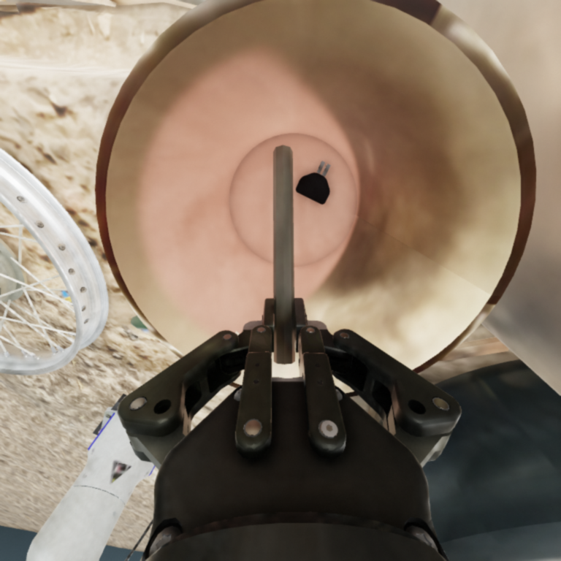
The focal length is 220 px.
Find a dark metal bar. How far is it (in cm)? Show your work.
Position in the image: (285, 330)
Endpoints: (282, 145), (284, 364)
Size in pixels = √((284 - 282)² + (364 - 145)²) = 219 px
Physical size ≈ 16.5 cm
Depth = focal length × physical size / size in pixels = 220 × 16.5 / 219 = 16.6 cm
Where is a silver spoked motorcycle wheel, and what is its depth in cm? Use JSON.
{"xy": [44, 228], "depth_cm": 30.0}
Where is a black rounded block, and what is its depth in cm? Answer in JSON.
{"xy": [310, 185], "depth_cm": 26.1}
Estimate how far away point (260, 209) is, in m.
0.29
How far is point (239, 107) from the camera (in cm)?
14.5
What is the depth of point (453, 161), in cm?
11.2
